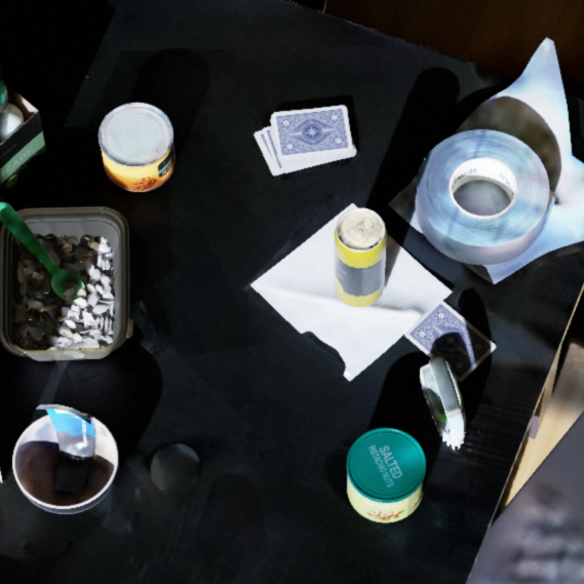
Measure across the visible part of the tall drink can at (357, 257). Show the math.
Physical size ≈ 5.7 cm
Opposite edges: (334, 257), (385, 258)
Size in the image = √((385 - 334)² + (258 - 257)²) = 51 px
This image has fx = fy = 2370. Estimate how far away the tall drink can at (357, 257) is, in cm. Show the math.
Distance = focal length × physical size / size in the image = 2370 × 5.7 / 51 = 264.9 cm
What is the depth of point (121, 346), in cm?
269.2
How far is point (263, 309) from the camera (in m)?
2.71
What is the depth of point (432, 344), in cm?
269.8
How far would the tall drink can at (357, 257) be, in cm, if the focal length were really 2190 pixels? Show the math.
Distance = focal length × physical size / size in the image = 2190 × 5.7 / 51 = 244.8 cm
